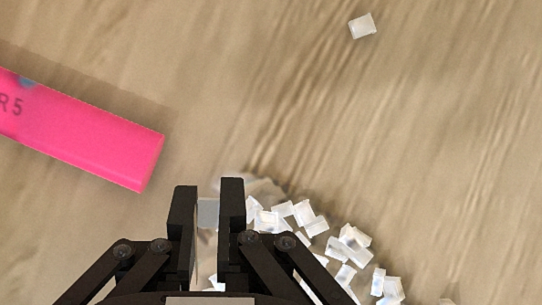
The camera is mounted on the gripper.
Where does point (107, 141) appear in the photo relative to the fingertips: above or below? above
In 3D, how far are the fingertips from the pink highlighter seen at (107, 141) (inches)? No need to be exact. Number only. 2
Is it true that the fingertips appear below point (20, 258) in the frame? no
